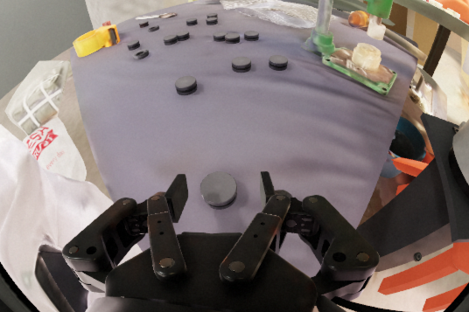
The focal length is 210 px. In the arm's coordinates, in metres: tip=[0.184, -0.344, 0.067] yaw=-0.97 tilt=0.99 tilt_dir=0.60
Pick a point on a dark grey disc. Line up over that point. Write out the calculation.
Dark grey disc: at (223, 196)
Where the gripper would land: (225, 192)
Offset right in the image ≈ -0.002 m
Offset up in the image ≈ -0.003 m
Image right, in the arm's axes = (cos(yaw), sin(yaw)) = (cos(-0.97), sin(-0.97)) = (0.565, -0.825)
Image up, in the arm's axes = (-sin(yaw), cos(yaw)) = (0.825, 0.565)
Move = offset right × image right + offset up × image up = -0.002 × (0.565, -0.825) + (-0.003) × (0.825, 0.565) = (-0.004, 0.000) m
Goal = tip + move = (0.184, -0.344) + (-0.004, 0.000) = (0.180, -0.344) m
Length of the move = √((-0.004)² + 0.000²) = 0.004 m
Lined up before moving (within 0.02 m)? 0.004 < 0.02, so yes
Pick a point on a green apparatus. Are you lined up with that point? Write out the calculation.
Green apparatus: at (378, 0)
Where the gripper would land: (225, 192)
Offset right in the image ≈ 0.248 m
Offset up in the image ≈ 0.235 m
Image right, in the arm's axes = (cos(yaw), sin(yaw)) = (cos(-0.97), sin(-0.97)) = (0.565, -0.825)
Image up, in the arm's axes = (-sin(yaw), cos(yaw)) = (0.825, 0.565)
Move = offset right × image right + offset up × image up = 0.248 × (0.565, -0.825) + 0.235 × (0.825, 0.565) = (0.334, -0.072) m
Goal = tip + move = (0.184, -0.344) + (0.334, -0.072) = (0.518, -0.416) m
Length of the move = √(0.334² + (-0.072)²) = 0.342 m
Lined up (within 0.02 m)? 0.342 ≥ 0.02, so no
